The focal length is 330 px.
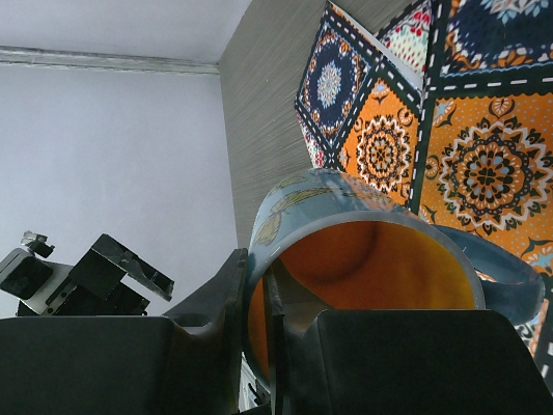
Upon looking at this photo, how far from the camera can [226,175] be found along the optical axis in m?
0.899

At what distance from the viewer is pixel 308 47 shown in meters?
0.429

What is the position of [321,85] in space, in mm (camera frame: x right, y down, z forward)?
(54, -150, 405)

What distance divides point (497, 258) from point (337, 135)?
24.9 centimetres

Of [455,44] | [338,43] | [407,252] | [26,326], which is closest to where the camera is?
[26,326]

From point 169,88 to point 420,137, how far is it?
2.430ft

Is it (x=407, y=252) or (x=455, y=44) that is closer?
(x=407, y=252)

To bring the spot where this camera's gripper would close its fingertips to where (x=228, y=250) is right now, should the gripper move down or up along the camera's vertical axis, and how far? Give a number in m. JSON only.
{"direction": "down", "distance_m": 0.101}

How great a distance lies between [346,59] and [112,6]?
49.8 centimetres

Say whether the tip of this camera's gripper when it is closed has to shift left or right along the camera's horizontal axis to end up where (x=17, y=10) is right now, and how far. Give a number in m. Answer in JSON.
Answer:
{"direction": "left", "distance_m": 0.461}

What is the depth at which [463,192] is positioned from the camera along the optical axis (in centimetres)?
24.5

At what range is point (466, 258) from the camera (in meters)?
0.110

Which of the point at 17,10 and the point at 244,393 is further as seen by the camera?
the point at 244,393

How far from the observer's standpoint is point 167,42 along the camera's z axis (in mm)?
743

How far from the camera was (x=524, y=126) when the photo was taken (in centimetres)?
20.7

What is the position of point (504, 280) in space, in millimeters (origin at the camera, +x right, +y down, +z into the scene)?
(106, 34, 158)

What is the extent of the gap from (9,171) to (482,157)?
0.865 metres

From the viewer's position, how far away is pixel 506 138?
21.6 centimetres

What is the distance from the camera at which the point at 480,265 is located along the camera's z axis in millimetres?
176

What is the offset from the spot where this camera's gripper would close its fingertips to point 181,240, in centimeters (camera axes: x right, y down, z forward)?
(-23.9, 6.8, 69.7)

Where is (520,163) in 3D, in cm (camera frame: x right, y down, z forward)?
(15.1, -2.7, 21.1)

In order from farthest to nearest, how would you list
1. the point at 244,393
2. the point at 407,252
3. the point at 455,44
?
the point at 244,393
the point at 455,44
the point at 407,252

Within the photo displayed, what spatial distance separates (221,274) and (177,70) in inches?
33.12

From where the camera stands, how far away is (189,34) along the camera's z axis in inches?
28.57

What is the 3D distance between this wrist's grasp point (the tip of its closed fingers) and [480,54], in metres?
0.204

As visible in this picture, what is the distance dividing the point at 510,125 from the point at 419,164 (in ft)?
0.238

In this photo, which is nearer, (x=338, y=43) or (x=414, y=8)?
(x=414, y=8)
